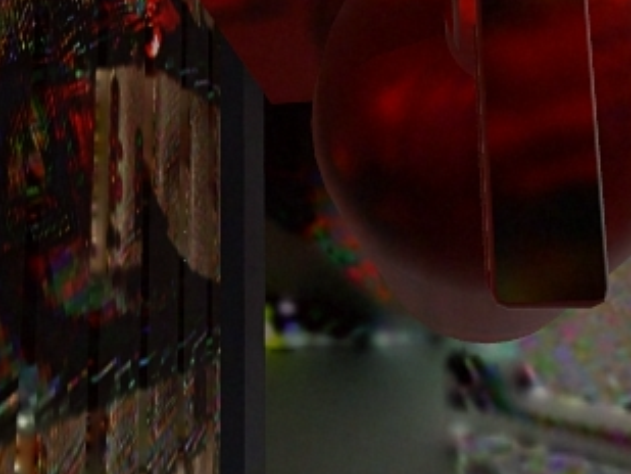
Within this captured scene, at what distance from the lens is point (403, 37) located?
0.863 ft

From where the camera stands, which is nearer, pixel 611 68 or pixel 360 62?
pixel 611 68

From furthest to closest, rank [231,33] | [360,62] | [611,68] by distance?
[231,33]
[360,62]
[611,68]

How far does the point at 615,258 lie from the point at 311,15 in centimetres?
24.1

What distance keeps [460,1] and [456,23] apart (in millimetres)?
16

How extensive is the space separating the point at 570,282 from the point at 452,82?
0.320 ft

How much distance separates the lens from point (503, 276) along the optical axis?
17.2cm

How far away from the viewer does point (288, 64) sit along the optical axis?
22.17 inches

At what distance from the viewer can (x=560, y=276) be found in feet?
0.56

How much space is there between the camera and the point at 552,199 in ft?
0.57

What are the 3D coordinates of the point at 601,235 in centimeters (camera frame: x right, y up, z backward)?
(5.0, 0.0, -17.1)

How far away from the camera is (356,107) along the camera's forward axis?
279 mm

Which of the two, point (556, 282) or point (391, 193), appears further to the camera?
point (391, 193)

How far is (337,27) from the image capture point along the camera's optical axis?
0.971ft

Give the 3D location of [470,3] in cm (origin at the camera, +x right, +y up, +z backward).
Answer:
(3.3, 5.0, -20.1)

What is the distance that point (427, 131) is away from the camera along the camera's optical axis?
0.26 m

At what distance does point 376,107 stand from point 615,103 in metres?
0.06
